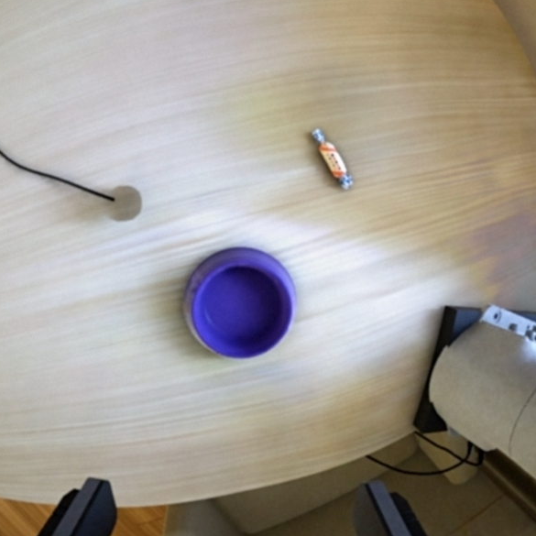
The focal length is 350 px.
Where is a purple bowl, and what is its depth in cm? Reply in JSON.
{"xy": [219, 304], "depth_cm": 36.6}
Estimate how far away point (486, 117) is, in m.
0.375
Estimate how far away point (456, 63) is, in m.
0.366
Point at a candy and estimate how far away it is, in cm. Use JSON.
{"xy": [328, 155], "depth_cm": 34.9}
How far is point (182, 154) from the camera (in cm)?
35.4
